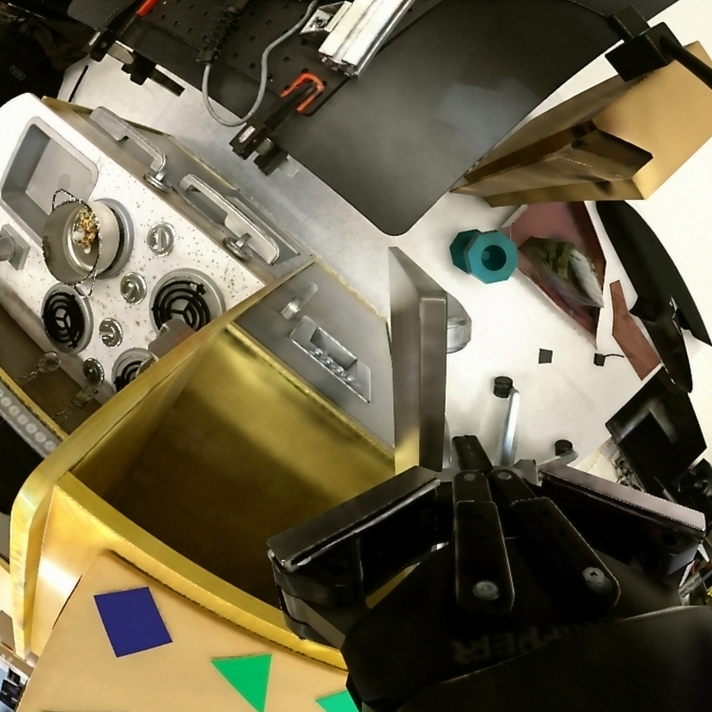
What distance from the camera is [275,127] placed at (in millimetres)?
327

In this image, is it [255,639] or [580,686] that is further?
[255,639]

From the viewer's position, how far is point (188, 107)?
36.46 inches

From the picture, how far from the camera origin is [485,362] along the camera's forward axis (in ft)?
3.82

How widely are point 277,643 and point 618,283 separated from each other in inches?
52.03

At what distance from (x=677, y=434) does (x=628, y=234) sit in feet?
3.19

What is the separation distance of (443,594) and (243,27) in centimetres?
48.3

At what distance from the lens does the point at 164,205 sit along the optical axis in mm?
502

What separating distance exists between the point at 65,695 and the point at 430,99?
19.51 inches

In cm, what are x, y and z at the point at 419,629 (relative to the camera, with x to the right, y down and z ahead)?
(1.2, 5.3, 6.1)

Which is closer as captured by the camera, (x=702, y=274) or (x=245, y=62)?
(x=245, y=62)

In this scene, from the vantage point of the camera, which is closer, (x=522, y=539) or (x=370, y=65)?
(x=522, y=539)

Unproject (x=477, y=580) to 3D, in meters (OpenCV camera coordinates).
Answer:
(0.025, 0.046, 0.066)

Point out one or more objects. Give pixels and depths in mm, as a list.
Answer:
- silver pot (62, 258): 483 mm
- grey door (426, 438): 129 mm

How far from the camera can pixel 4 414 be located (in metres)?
0.31

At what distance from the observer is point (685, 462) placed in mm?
1262

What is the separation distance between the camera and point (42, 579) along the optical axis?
160 mm

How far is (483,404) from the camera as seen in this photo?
47.72 inches
